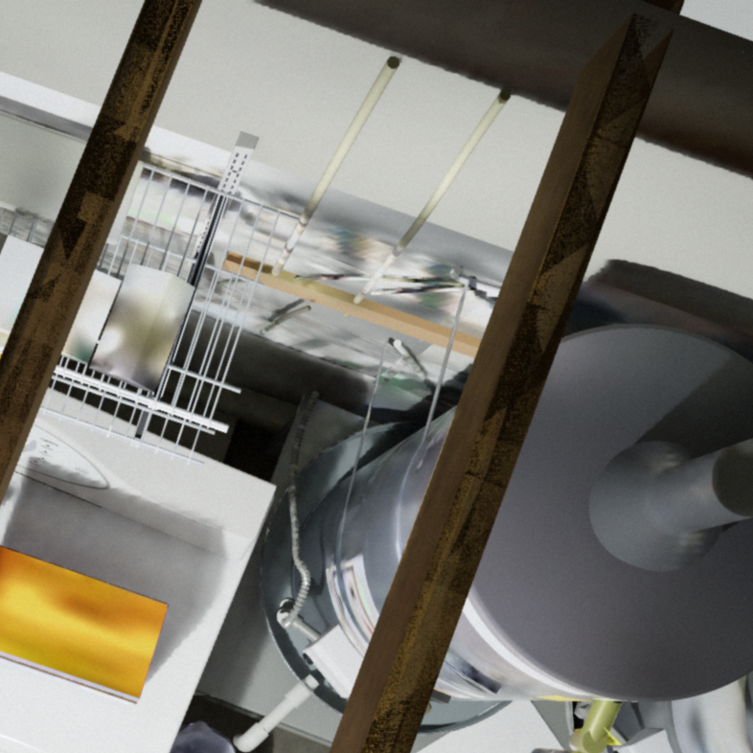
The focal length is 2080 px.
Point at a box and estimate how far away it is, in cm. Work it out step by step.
Position in the image: (134, 342)
Edges: (121, 381), (164, 271)
Apparent span = √((164 − 121)² + (381 − 271)²) = 118 px
Actual span ≈ 15.5 cm
Depth = focal length × actual span / apparent span = 2080 × 15.5 / 118 = 273.2 cm
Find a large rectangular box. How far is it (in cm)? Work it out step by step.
Position in the image: (97, 633)
Edges: (47, 677), (82, 574)
Apparent span = √((82 − 47)² + (677 − 574)²) = 109 px
Actual span ≈ 16.2 cm
Depth = focal length × actual span / apparent span = 2080 × 16.2 / 109 = 309.1 cm
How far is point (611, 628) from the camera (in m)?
2.497
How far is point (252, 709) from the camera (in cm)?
391.1
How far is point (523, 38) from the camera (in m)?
2.004
